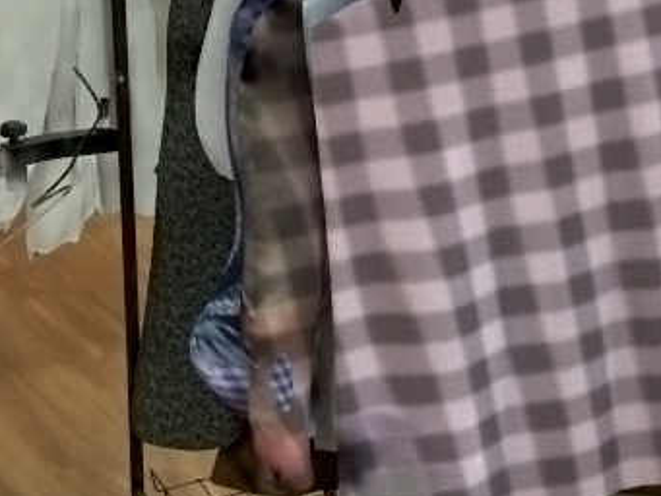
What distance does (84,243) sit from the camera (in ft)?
15.914

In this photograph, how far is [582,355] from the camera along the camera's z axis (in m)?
2.882

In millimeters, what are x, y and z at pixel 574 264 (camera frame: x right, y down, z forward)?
(256, 17, 2835)

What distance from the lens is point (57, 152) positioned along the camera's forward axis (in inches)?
108.42

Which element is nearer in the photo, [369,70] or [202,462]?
[369,70]

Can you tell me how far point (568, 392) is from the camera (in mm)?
2894

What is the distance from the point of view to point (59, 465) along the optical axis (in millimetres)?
4230

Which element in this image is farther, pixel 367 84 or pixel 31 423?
pixel 31 423

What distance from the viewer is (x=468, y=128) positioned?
2748 millimetres

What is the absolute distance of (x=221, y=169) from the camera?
9.396 ft

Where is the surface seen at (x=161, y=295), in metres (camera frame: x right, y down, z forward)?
(-0.187, 0.053, 3.004)

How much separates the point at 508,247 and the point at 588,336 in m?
0.140

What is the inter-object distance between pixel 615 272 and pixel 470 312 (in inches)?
6.44

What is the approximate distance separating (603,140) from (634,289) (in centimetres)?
17.9

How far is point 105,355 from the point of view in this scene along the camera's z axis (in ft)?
14.813

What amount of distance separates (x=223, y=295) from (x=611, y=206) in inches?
16.47
